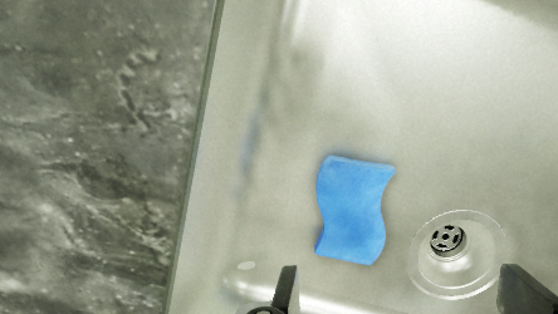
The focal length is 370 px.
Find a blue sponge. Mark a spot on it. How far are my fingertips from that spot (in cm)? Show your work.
Where the fingertips would meet: at (394, 272), depth ≈ 17.0 cm
Blue sponge: at (365, 241), depth ≈ 38.7 cm
Forward = object depth − fingertip depth = 38.7 − 17.0 = 21.7 cm
Right of the fingertips ≈ 0.6 cm
Down from the fingertips ≈ 0.8 cm
Straight-line distance = √(forward² + right² + down²) = √(21.7² + 0.6² + 0.8²) = 21.7 cm
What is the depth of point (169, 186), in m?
0.23
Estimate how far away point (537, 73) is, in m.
0.34
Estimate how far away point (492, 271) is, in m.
0.43
